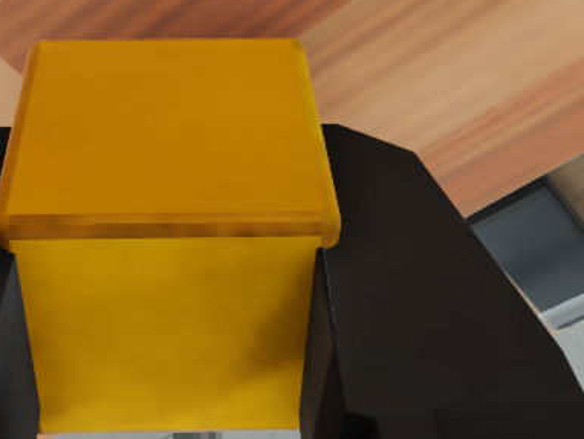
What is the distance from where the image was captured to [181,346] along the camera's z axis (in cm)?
8.7

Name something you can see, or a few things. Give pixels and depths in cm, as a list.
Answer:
- yellow cube [104, 193]: 7.9 cm

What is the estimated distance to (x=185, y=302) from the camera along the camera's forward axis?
3.25 inches

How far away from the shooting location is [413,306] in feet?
0.246

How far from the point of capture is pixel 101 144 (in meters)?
0.084

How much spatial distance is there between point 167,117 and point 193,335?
20 mm

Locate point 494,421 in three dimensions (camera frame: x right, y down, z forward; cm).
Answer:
(1.4, 1.4, 6.6)

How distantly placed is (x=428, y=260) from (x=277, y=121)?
2.0 cm

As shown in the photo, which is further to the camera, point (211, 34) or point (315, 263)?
point (211, 34)

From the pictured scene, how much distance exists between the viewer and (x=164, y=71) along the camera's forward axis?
0.093m

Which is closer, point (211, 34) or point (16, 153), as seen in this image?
point (16, 153)

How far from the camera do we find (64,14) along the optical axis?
127 millimetres

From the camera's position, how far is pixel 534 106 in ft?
0.481

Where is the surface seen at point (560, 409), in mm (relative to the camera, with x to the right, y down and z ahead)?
(18, 13, 68)

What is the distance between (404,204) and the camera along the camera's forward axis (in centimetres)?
8.6

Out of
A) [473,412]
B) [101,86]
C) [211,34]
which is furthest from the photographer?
[211,34]
